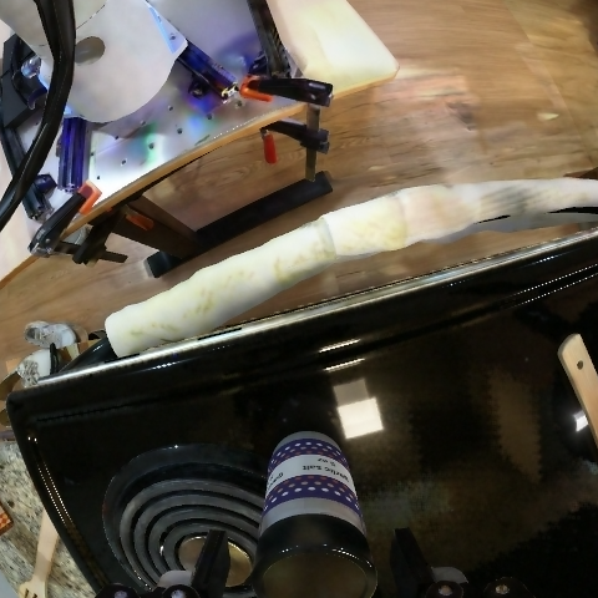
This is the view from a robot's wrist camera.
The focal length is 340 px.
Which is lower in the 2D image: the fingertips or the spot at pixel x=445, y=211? the fingertips
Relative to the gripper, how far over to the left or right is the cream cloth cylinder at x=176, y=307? left: 103mm
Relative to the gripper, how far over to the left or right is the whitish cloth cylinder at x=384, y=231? right: 60mm
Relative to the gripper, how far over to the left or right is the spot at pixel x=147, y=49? left: 169mm
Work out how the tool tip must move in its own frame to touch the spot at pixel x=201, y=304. left: 82mm / up: 103mm / forward: 137mm
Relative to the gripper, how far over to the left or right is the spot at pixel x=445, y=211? right: 111mm
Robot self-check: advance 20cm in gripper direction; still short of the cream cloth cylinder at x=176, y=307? no
